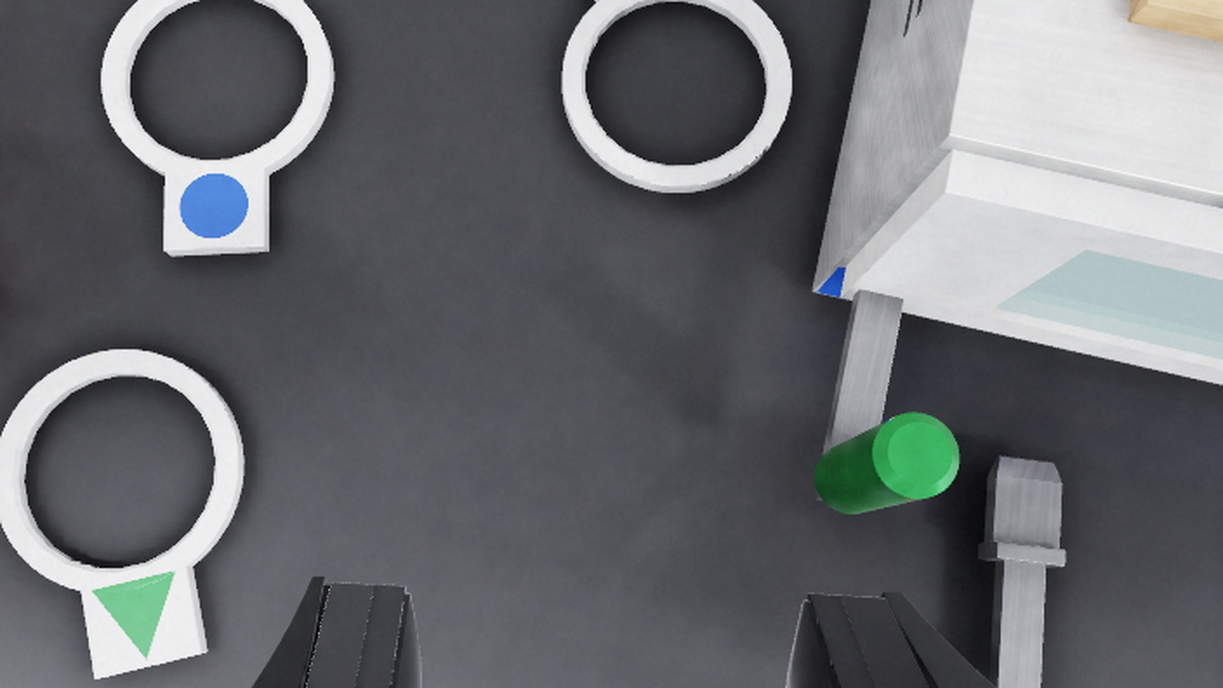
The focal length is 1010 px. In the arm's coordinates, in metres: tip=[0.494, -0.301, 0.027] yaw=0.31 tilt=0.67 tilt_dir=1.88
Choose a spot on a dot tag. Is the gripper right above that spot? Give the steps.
Dot tag: at (202, 216)
Going straight down, the gripper lands at: (580, 611)
Error right in the image ≈ -0.097 m
Error up in the image ≈ 0.100 m
Image right, in the arm's axes = (cos(yaw), sin(yaw)) = (cos(0.31), sin(0.31)) = (0.952, 0.305)
Image up, in the arm's axes = (-sin(yaw), cos(yaw)) = (-0.305, 0.952)
Move = error right · image right + error up · image up = -0.097 · (0.952, 0.305) + 0.100 · (-0.305, 0.952) = (-0.123, 0.066) m
Target = tip + move = (0.494, -0.301) + (-0.123, 0.066) = (0.371, -0.235) m
Distance to move = √((-0.123)² + 0.066²) = 0.140 m
Lined up (within 0.02 m)? 0.140 ≥ 0.02, so no
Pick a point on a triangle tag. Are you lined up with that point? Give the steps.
Triangle tag: at (146, 595)
Going straight down, the gripper lands at: (580, 611)
Error right in the image ≈ -0.106 m
Error up in the image ≈ 0.004 m
Image right, in the arm's axes = (cos(yaw), sin(yaw)) = (cos(0.31), sin(0.31)) = (0.952, 0.305)
Image up, in the arm's axes = (-sin(yaw), cos(yaw)) = (-0.305, 0.952)
Move = error right · image right + error up · image up = -0.106 · (0.952, 0.305) + 0.004 · (-0.305, 0.952) = (-0.102, -0.029) m
Target = tip + move = (0.494, -0.301) + (-0.102, -0.029) = (0.392, -0.330) m
Distance to move = √((-0.102)² + (-0.029)²) = 0.106 m
Lined up (within 0.02 m)? 0.106 ≥ 0.02, so no
